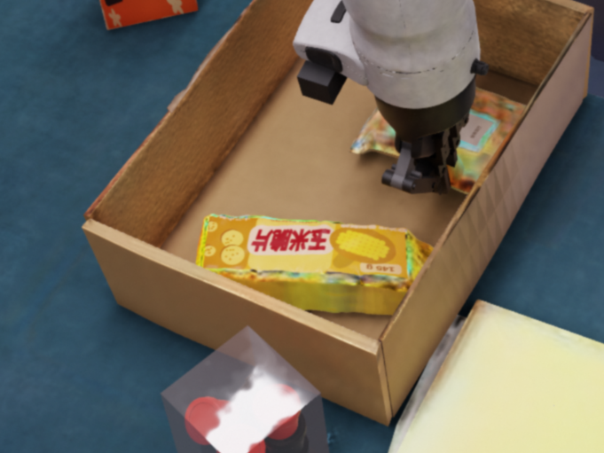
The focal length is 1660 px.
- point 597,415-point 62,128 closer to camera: point 597,415
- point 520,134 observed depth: 4.2 ft
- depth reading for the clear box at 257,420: 3.7 ft
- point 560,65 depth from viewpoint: 4.3 ft
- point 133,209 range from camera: 4.3 ft
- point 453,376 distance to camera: 4.1 ft
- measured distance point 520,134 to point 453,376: 0.6 ft
